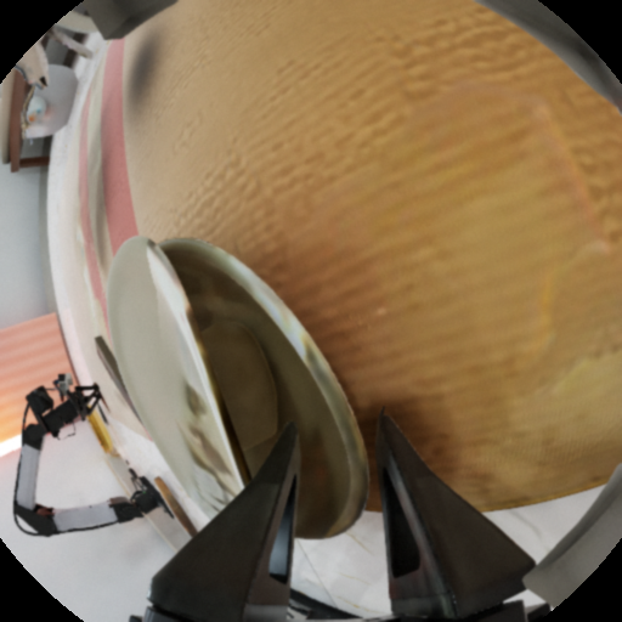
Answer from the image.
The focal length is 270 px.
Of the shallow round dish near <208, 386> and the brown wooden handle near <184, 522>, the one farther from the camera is the brown wooden handle.
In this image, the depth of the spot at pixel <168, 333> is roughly 0.083 meters.
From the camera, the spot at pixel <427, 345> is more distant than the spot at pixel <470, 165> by 0.022 meters.
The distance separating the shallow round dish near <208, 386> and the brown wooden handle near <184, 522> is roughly 0.643 meters.
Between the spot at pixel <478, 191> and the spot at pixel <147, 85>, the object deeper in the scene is the spot at pixel <147, 85>.
